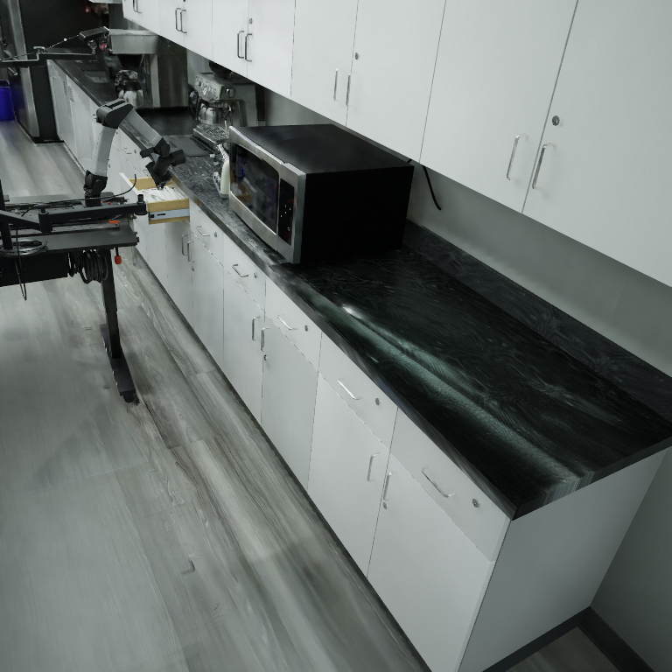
What's the camera depth reading for the white drawer at pixel (208, 232) in meters? Leave out the unit.
Answer:
2.67
depth from camera for the spot at (229, 479)
I need it in meters. Leave out the unit.
Answer:
2.47
Quick one: depth of the spot at (502, 290) in meters? Leave out the unit.
Answer:
2.03
i need the depth for the microwave oven at pixel (335, 214)
I need it in meters. Leave out the unit.
Answer:
2.11
Could you work out the distance between the white drawer at pixel (208, 232) and the cabinet door at pixel (239, 354) in meters? Leave out the unit.
Answer:
0.55
